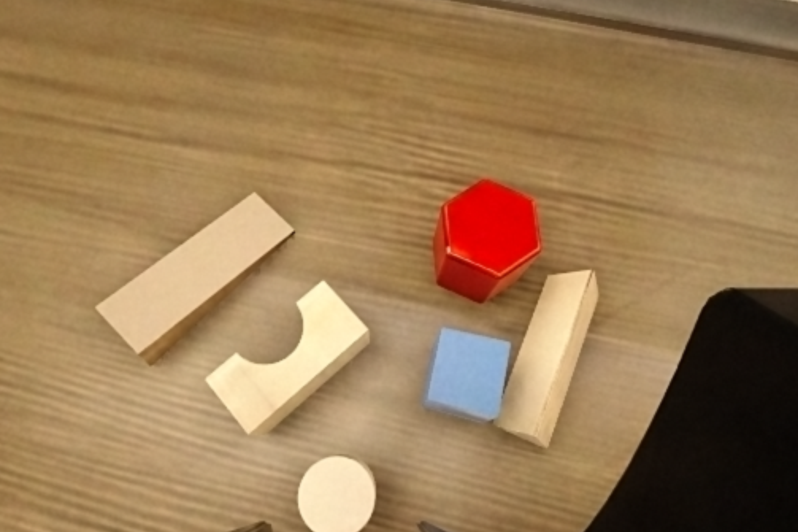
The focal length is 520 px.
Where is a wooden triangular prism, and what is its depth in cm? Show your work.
Pixel: (521, 410)
Edges: (519, 436), (576, 271)
Size in the image = sqrt((576 - 519)^2 + (436 - 271)^2) = 175 px
Real size: about 7.6 cm
Distance = focal length * real size / size in the image = 520 * 7.6 / 175 = 22.6 cm
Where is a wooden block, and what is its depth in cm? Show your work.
Pixel: (321, 313)
Edges: (230, 410), (351, 309)
Size in the image = sqrt((351 - 230)^2 + (410 - 309)^2) = 158 px
Real size: about 6.1 cm
Distance = focal length * real size / size in the image = 520 * 6.1 / 158 = 20.1 cm
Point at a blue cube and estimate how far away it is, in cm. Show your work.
Pixel: (460, 364)
Edges: (458, 415), (475, 333)
Size in the image = sqrt((475 - 458)^2 + (415 - 333)^2) = 84 px
Real size: about 3.4 cm
Distance = focal length * real size / size in the image = 520 * 3.4 / 84 = 21.0 cm
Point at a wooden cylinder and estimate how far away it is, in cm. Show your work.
Pixel: (333, 485)
Edges: (298, 497), (375, 497)
Size in the image = 375 - 298 = 77 px
Real size: about 2.9 cm
Distance = focal length * real size / size in the image = 520 * 2.9 / 77 = 19.6 cm
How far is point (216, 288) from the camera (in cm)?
23.1
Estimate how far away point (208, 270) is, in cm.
23.4
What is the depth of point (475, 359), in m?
0.202
